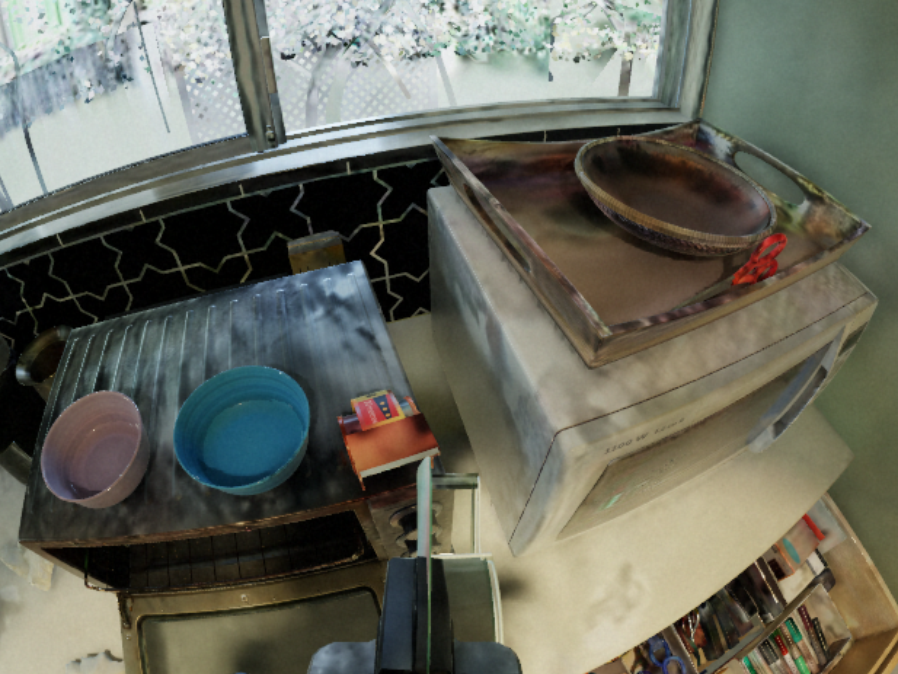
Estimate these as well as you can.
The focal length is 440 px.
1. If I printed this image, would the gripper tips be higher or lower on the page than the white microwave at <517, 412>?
Lower
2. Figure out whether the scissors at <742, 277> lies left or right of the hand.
Right
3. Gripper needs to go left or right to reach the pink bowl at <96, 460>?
Left
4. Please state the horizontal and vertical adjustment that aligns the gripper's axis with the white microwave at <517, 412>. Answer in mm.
82mm right and 51mm down
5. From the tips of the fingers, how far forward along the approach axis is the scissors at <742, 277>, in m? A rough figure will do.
About 0.26m
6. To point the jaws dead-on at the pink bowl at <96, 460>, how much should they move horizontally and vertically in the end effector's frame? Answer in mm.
302mm left and 101mm down
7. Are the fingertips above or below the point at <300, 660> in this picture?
Above
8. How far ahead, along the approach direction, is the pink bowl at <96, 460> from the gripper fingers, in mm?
About 207mm
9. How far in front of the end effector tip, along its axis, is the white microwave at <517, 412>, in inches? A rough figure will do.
About 11in
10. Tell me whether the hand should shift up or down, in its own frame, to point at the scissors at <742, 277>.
Up
